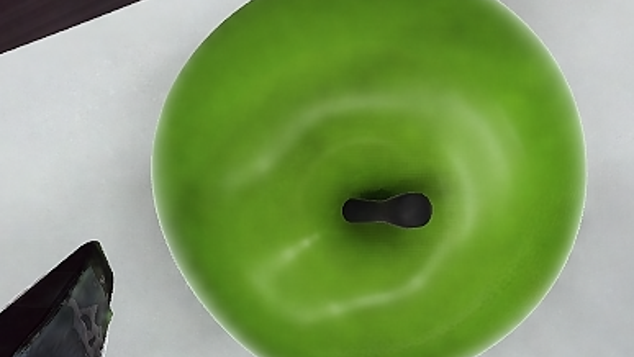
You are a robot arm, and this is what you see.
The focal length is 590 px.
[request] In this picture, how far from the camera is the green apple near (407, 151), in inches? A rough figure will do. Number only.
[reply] 3
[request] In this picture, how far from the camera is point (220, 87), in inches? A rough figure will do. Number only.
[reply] 4
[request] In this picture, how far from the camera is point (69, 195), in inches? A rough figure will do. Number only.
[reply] 7
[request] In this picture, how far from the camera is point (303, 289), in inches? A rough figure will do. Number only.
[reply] 4
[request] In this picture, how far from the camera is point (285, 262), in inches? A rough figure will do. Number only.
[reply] 4
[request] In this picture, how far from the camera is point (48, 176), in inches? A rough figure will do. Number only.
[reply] 7
